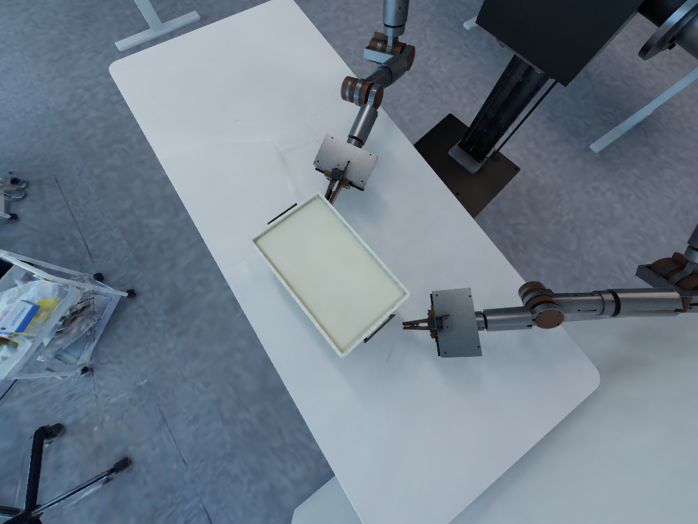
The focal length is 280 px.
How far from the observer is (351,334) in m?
0.549

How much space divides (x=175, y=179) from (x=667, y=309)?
1.216 m

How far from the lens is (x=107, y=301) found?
141.5 centimetres

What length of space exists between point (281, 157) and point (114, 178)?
1494 millimetres

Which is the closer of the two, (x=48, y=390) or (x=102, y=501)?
(x=102, y=501)

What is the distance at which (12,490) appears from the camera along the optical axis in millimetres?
1260

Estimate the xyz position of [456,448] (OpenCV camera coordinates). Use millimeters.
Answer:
(259, 449, 662)

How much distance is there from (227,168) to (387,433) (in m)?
0.854

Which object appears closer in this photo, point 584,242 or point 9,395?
point 9,395

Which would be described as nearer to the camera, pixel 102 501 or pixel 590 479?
pixel 590 479

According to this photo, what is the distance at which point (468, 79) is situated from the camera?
2.025m

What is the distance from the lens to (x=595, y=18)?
551 millimetres

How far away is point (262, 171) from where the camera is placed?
0.843 m

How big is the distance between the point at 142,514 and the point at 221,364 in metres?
0.691

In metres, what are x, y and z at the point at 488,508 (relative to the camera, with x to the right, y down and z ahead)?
(0.323, 0.571, 0.637)

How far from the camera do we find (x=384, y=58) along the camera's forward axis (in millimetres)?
861

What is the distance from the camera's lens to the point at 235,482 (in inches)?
51.21
